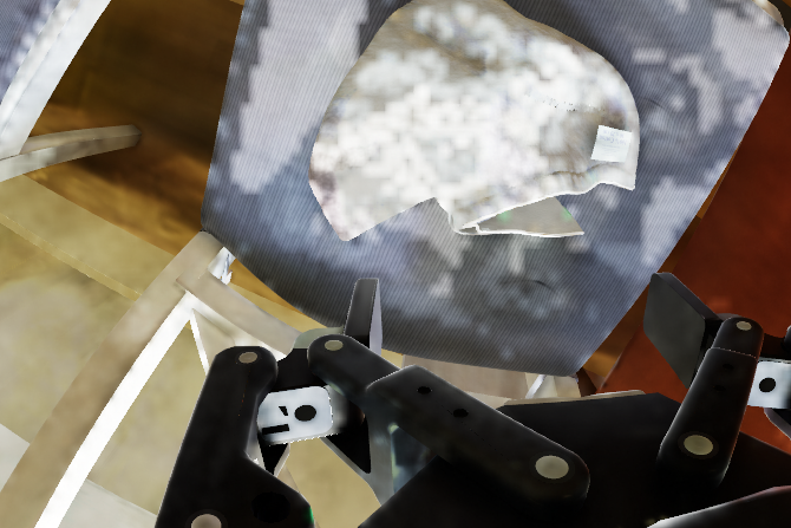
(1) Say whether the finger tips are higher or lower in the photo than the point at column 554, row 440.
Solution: Higher.
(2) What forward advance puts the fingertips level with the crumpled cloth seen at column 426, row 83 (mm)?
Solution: 139 millimeters.
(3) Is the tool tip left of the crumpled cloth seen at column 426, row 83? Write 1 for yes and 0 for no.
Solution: 0
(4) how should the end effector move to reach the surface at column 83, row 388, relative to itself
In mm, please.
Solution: Left by 226 millimeters, down by 91 millimeters and forward by 57 millimeters.
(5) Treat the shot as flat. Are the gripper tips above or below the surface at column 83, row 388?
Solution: Above.
